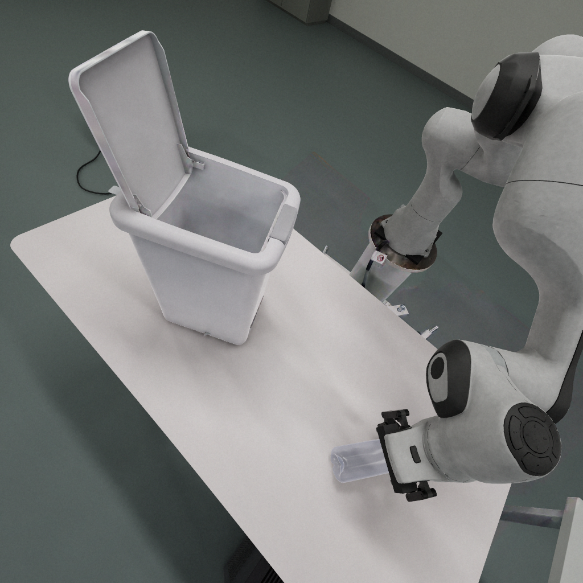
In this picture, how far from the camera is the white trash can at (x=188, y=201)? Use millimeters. approx. 587 mm
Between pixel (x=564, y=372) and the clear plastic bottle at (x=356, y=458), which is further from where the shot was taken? the clear plastic bottle at (x=356, y=458)
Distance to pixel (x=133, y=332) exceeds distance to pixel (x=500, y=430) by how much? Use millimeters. approx. 336 mm
